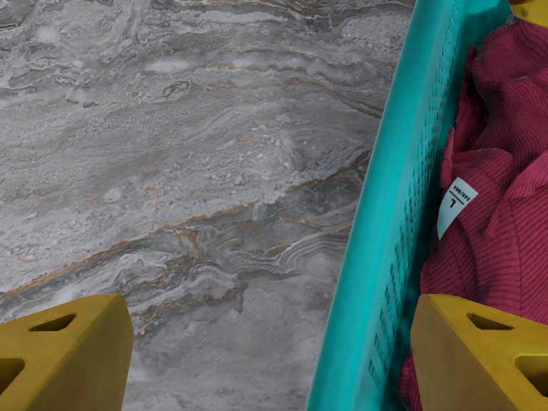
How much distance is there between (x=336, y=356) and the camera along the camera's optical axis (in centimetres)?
14.5

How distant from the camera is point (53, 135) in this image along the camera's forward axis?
0.337 meters

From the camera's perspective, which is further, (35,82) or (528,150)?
(35,82)

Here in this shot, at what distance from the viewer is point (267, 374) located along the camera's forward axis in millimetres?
251

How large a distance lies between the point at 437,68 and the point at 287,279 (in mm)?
138

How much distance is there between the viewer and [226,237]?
0.952 feet

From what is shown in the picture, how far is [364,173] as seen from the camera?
306 millimetres

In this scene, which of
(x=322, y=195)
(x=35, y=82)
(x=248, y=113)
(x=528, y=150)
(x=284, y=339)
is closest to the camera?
(x=528, y=150)

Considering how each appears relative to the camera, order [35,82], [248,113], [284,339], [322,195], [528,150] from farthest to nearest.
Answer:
[35,82], [248,113], [322,195], [284,339], [528,150]

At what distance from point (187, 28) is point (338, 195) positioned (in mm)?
191

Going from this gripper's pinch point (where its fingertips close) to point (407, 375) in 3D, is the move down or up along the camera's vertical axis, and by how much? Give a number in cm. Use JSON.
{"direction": "down", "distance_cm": 5.7}

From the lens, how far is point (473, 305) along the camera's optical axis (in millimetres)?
79

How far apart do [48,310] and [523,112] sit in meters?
0.261

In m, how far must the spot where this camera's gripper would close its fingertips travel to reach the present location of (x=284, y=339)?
0.175

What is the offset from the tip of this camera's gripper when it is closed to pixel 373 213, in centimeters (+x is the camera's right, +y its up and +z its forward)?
(3.5, 1.6, 7.4)

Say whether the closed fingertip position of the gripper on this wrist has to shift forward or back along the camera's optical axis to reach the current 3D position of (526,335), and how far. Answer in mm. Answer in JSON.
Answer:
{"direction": "back", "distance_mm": 23}

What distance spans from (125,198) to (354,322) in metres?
0.204

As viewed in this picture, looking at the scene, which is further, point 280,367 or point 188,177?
point 188,177

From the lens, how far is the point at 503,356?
0.065 m

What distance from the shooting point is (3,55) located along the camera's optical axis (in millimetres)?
379

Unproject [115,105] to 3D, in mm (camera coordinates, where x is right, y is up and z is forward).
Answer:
(-116, 73, 346)

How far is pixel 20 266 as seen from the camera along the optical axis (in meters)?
0.290

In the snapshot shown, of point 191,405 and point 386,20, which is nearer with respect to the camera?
point 191,405

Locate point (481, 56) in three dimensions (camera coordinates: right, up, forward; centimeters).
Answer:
(13.1, 9.4, 30.2)

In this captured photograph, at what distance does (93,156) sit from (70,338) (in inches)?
10.98

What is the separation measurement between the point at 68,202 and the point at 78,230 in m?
0.023

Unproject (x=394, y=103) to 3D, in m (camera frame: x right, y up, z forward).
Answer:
(0.048, 0.041, 0.190)
